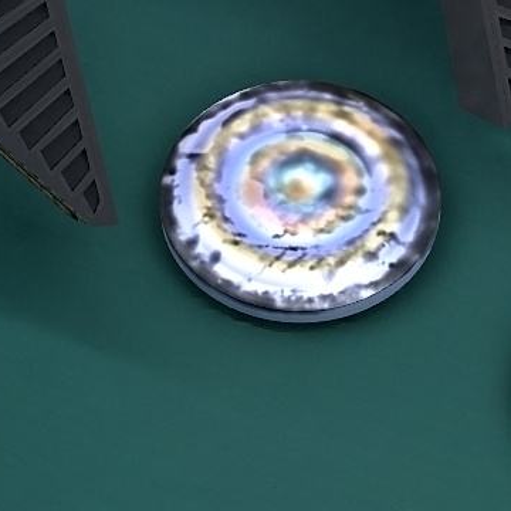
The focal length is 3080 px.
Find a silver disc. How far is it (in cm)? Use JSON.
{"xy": [250, 188], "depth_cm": 51.6}
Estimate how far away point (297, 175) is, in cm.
51.8
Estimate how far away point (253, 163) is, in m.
0.519
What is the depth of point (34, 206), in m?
0.523
